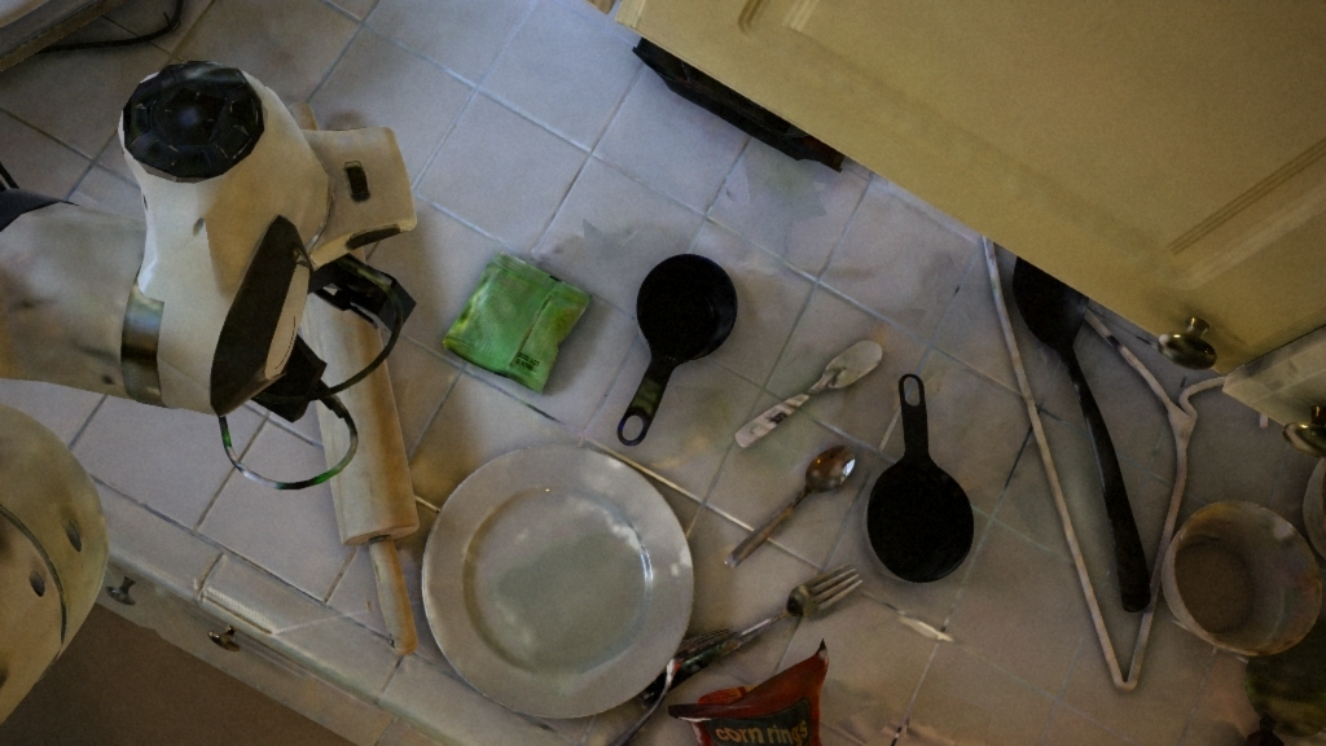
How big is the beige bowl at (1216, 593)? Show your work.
Real size ≈ 14.0 cm
Edge pixels: (1172, 542), (1317, 615)
Apparent size = √((1317 − 1172)² + (615 − 542)²) = 162 px
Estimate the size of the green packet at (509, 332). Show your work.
Real size ≈ 9.7 cm
Edge pixels: (488, 371), (543, 271)
Apparent size = √((543 − 488)² + (371 − 271)²) = 114 px
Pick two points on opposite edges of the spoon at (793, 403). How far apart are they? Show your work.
Real size ≈ 15.3 cm
Edge pixels: (737, 441), (880, 346)
Apparent size = √((880 − 737)² + (441 − 346)²) = 172 px
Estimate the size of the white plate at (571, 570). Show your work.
Real size ≈ 21.1 cm
Edge pixels: (558, 444), (558, 718)
Apparent size = 718 − 444 = 274 px
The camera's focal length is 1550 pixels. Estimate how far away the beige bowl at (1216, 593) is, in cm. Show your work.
Depth = focal length × real size / apparent size = 1550 × 14.0 / 162 = 134.0 cm
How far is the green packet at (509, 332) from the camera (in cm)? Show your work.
Depth = focal length × real size / apparent size = 1550 × 9.7 / 114 = 131.9 cm
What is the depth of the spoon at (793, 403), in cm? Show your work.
Depth = focal length × real size / apparent size = 1550 × 15.3 / 172 = 137.9 cm
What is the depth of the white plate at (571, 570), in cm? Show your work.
Depth = focal length × real size / apparent size = 1550 × 21.1 / 274 = 119.4 cm
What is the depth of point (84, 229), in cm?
79.8
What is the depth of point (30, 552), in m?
0.575
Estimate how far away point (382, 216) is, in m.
0.915
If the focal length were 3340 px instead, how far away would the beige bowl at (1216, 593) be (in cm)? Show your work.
Depth = focal length × real size / apparent size = 3340 × 14.0 / 162 = 288.6 cm
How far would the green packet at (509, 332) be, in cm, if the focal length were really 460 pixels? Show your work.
Depth = focal length × real size / apparent size = 460 × 9.7 / 114 = 39.1 cm
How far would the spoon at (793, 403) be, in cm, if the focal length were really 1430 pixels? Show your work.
Depth = focal length × real size / apparent size = 1430 × 15.3 / 172 = 127.2 cm
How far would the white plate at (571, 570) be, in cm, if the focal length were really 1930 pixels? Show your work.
Depth = focal length × real size / apparent size = 1930 × 21.1 / 274 = 148.6 cm
